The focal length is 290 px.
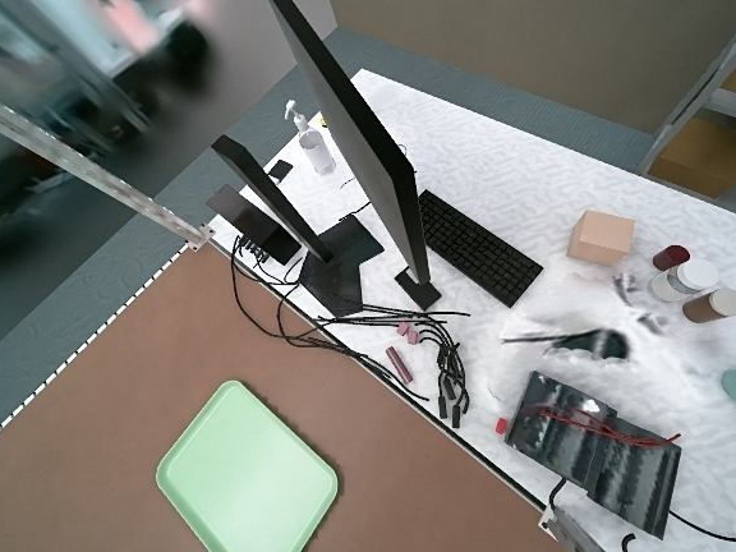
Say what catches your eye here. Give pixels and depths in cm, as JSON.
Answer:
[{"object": "monitor", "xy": [377, 153], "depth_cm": 33.5}, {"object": "pump bottle", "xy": [316, 146], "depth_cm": 84.8}, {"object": "brown jar", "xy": [694, 311], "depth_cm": 52.9}, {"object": "green tray", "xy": [275, 486], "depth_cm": 66.9}, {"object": "keyboard", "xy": [473, 256], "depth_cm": 72.0}]

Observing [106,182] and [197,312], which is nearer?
[106,182]

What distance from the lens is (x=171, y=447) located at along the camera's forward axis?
0.75 m

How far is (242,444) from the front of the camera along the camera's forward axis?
72.2 cm

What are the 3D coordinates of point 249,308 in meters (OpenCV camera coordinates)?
(-0.311, 0.089, 0.853)

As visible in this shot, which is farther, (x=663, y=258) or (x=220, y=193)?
(x=220, y=193)

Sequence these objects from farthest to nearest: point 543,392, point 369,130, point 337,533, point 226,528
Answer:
point 226,528 > point 337,533 > point 543,392 > point 369,130

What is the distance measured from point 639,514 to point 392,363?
0.51 metres

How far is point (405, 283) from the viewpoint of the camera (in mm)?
741

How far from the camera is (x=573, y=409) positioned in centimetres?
52.1

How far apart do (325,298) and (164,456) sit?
1.718 ft

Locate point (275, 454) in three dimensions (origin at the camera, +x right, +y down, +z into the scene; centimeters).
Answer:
(-19.8, 40.2, 69.3)

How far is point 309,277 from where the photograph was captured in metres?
0.82

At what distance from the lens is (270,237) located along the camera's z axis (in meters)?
0.77

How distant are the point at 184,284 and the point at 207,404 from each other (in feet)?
1.21

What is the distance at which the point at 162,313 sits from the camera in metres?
0.92

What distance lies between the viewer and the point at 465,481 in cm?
57.3

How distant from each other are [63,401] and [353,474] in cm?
82.2
